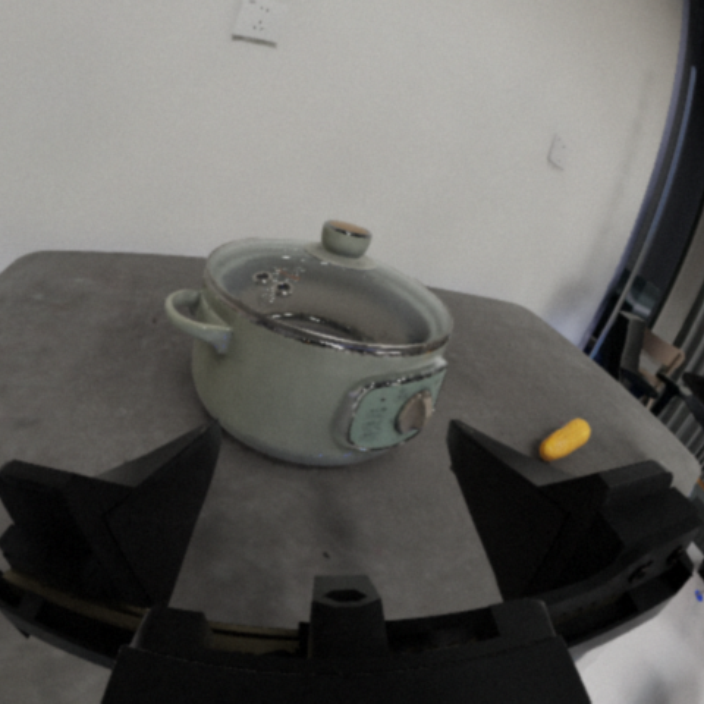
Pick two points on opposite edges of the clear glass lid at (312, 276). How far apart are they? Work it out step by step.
Real size ≈ 23.0 cm
Edges: (212, 251), (449, 311)
Apparent size = √((449 - 212)² + (311 - 251)²) = 244 px
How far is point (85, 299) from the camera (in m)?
0.436
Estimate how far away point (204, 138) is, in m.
0.551
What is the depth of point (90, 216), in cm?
54.8
